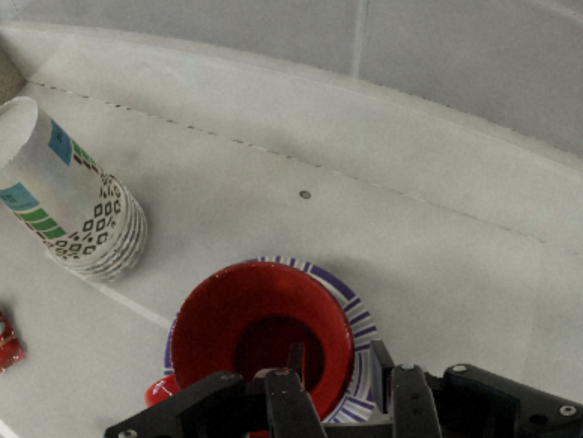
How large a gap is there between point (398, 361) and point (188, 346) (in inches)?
6.42

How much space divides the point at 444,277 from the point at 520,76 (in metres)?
0.17

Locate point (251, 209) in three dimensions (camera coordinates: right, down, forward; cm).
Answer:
(-3.5, -0.8, 32.5)

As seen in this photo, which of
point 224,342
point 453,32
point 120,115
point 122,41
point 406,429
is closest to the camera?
point 406,429

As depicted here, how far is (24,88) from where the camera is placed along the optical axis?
421 millimetres

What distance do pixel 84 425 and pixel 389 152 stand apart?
13.36 inches

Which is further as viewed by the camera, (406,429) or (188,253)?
(188,253)

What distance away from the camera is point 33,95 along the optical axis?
412mm

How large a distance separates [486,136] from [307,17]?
0.462 ft

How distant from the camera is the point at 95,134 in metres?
0.37

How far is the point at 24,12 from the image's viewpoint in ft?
1.00

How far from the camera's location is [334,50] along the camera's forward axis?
0.23 m

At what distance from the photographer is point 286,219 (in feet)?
1.05

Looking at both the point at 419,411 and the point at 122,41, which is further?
the point at 122,41

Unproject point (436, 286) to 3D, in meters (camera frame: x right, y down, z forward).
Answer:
(0.118, 0.057, 0.287)

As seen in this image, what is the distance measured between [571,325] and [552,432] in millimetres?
267

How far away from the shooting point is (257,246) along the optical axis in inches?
12.22

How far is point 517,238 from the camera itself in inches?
11.75

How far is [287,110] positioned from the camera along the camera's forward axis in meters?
0.28

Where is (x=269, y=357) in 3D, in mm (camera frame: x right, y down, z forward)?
(-17, 101, 262)

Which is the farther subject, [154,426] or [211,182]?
[211,182]

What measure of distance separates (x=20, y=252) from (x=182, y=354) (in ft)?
0.88

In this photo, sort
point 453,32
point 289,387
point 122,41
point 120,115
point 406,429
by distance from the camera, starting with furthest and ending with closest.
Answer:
point 120,115
point 122,41
point 453,32
point 289,387
point 406,429
